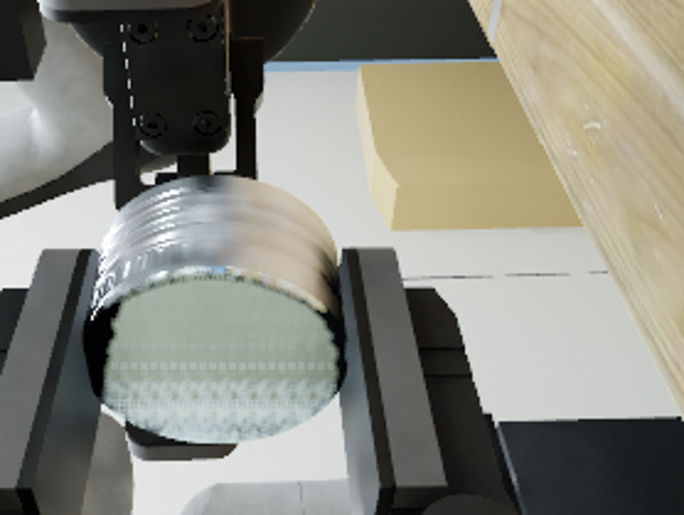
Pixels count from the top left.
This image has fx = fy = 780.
Q1. Looking at this photo, would you say point <153, 449> is nearer to the camera than the short silvery cylinder near <173, 351>?
A: No B: Yes
A1. A

Q2. Looking at this photo, would you say point <485, 491> is nearer to the camera than point <621, 449>?
A: No B: Yes
A2. B

Q3. Looking at this photo, would you say point <399, 218> is nearer to the camera than point <633, 146>?
A: No B: Yes
A3. A

Q4. Looking at this photo, would you say point <653, 60> is nearer to the camera than point <52, 277>?
A: No B: Yes
A4. A

